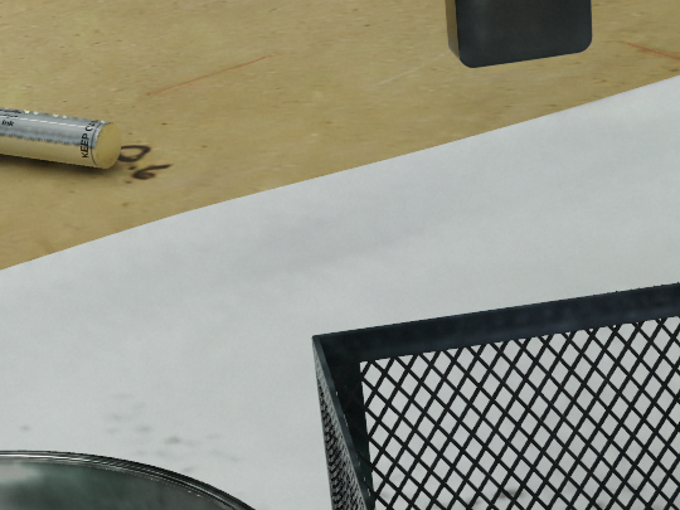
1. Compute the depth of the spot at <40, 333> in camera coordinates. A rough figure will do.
0.51 metres
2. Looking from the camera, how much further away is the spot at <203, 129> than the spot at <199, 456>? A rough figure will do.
0.19 metres
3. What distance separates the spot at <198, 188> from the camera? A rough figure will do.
0.60 metres
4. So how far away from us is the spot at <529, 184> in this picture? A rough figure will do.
0.57 metres
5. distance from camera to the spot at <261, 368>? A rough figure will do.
0.49 metres
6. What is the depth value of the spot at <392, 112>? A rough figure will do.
0.65 metres
